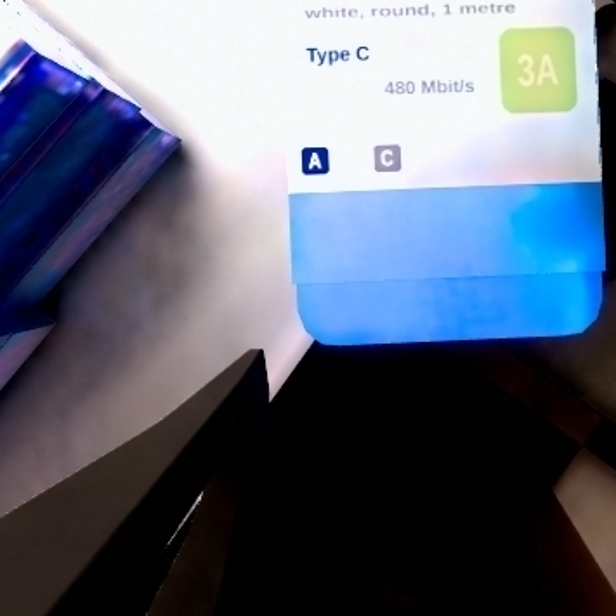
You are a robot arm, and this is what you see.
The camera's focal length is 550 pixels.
| the surface at column 602, row 21 distance from lens | 608 millimetres |
| deeper object, the surface at column 92, row 474 vs the surface at column 582, row 32 | The surface at column 582, row 32 |
| range to the surface at column 302, row 226 | 121 millimetres |
| estimated depth of the surface at column 575, row 186 | 113 millimetres |
| estimated depth of the surface at column 604, row 141 | 594 millimetres |
